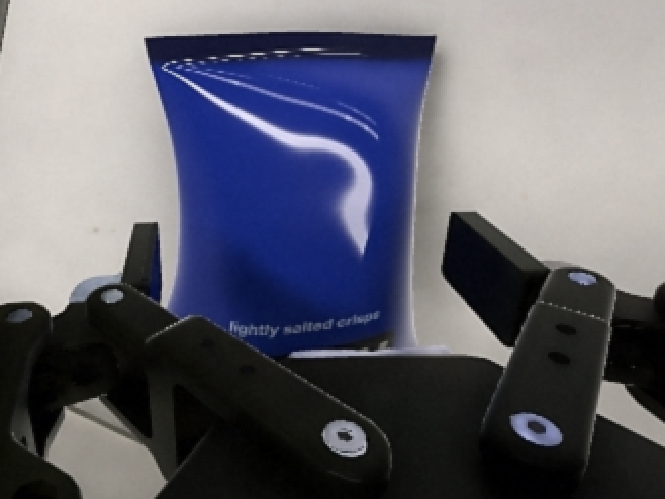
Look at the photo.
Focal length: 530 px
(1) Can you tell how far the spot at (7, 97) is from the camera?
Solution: approximately 213 millimetres
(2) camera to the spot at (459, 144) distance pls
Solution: approximately 231 millimetres
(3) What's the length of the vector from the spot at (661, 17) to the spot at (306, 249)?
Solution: approximately 143 millimetres
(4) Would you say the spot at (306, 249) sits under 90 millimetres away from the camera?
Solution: no
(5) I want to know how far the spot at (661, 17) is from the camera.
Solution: approximately 209 millimetres
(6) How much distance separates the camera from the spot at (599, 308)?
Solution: approximately 120 millimetres
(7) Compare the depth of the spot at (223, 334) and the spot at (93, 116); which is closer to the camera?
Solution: the spot at (223, 334)
